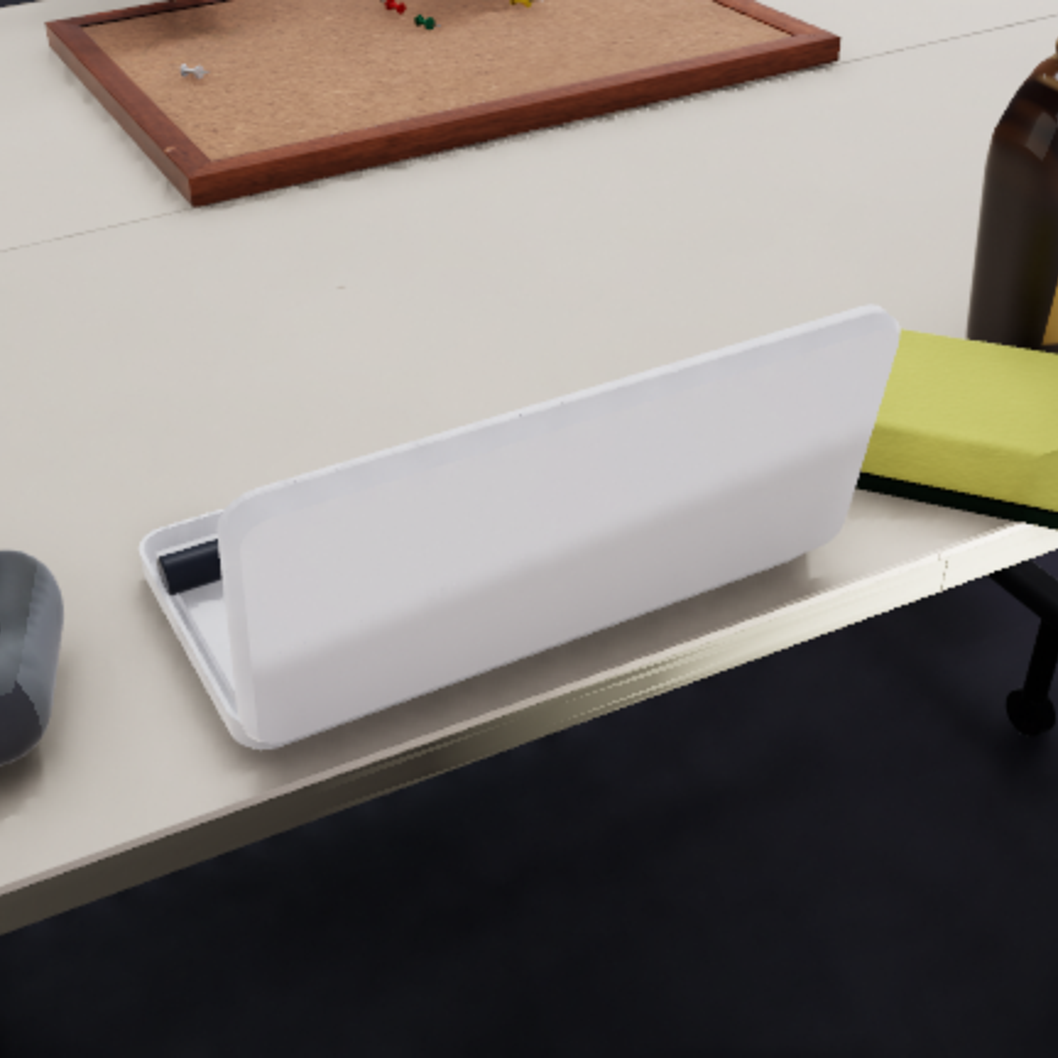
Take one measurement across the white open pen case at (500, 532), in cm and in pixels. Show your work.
True span ~ 22.0 cm
Endpoints: (184, 648), (883, 393)
Span in pixels = sqrt((883 - 184)**2 + (648 - 393)**2) = 744 px
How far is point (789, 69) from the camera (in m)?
0.847
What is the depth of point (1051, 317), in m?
0.535
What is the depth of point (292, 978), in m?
1.281
